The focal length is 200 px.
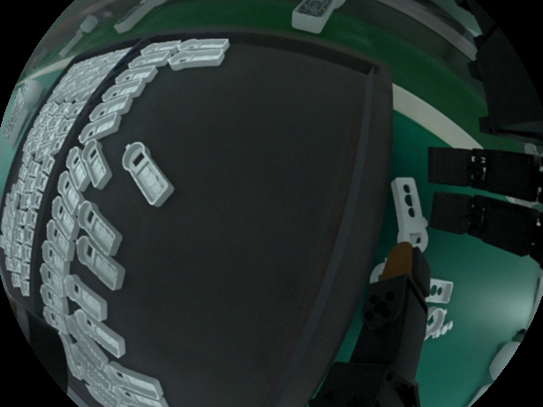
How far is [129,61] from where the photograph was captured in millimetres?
138

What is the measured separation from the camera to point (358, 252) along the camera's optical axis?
9.2cm

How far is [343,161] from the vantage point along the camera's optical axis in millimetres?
118

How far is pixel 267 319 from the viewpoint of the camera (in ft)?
0.321

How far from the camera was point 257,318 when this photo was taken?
9.8cm

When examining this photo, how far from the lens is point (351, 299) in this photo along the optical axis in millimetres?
87

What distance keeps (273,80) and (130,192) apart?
0.137m

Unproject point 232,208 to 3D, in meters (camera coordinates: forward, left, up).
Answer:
(0.112, 0.022, -0.003)

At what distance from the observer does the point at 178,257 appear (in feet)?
0.345

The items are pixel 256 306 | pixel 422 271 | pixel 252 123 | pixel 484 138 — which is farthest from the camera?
pixel 484 138

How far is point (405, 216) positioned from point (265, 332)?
11.3cm

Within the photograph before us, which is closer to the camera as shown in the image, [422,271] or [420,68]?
[422,271]

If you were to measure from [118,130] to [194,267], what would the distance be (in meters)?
0.137

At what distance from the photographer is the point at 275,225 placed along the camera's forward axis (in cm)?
10.9

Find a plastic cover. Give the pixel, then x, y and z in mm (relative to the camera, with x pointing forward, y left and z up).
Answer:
(103, 240), at (104, 122, -27)

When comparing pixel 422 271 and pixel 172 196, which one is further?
pixel 172 196

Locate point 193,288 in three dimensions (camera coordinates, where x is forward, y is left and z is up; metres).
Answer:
(0.101, 0.046, -0.050)

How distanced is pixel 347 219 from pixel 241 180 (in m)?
0.065
